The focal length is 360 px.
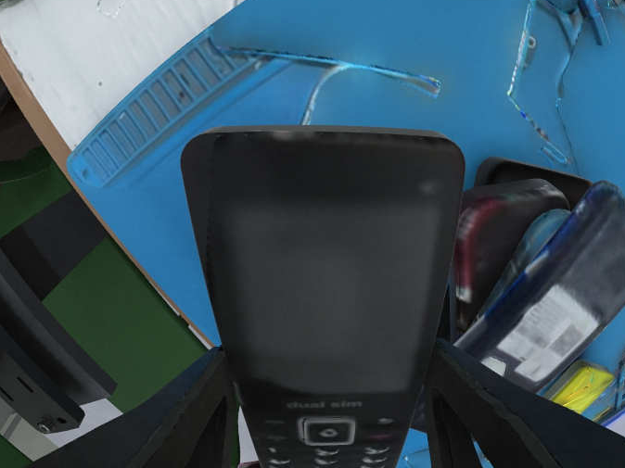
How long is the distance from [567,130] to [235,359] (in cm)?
17.0

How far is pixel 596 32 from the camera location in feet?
0.37

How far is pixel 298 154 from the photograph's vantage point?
0.06 m

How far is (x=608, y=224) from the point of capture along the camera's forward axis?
0.10 metres

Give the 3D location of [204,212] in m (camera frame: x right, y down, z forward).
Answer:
(-0.021, -0.004, 0.069)

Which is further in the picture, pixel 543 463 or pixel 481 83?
pixel 481 83

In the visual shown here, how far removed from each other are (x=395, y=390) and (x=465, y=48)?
13.0 cm

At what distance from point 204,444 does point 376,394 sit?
48 mm

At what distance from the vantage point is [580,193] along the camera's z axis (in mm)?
136

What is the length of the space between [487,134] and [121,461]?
0.16 meters

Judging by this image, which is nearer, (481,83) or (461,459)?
(461,459)

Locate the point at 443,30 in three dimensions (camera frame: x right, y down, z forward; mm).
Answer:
(53, -82, 124)

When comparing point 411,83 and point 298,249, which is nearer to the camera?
point 298,249

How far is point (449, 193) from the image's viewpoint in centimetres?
6.7

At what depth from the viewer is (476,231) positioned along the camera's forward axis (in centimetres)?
12.7

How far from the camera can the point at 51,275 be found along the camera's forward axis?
8.87 inches

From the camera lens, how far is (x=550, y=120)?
13.7 cm
